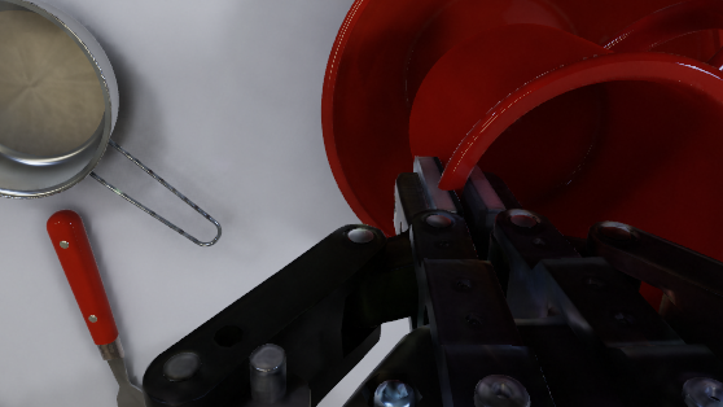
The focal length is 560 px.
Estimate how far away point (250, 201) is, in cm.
30.3
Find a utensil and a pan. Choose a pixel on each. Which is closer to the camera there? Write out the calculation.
Utensil: pixel (88, 288), depth: about 30.9 cm
Pan: pixel (16, 71), depth: about 27.5 cm
Depths: 27.5 < 30.9
Closer: pan
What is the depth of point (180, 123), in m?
0.29
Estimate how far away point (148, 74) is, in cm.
27.7
